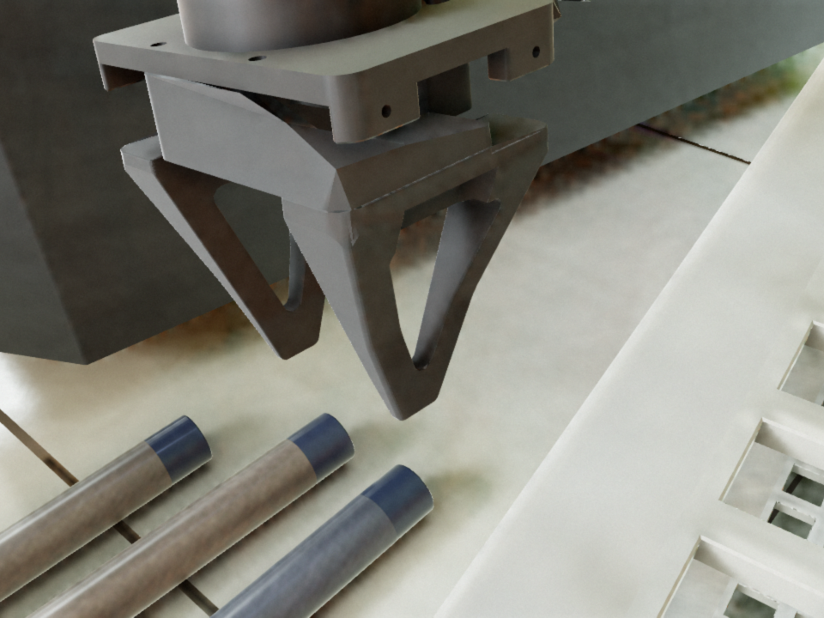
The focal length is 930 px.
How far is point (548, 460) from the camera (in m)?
0.11
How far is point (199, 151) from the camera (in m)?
0.22
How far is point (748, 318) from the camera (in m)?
0.12
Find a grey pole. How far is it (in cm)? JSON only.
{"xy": [215, 525], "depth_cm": 37.7}
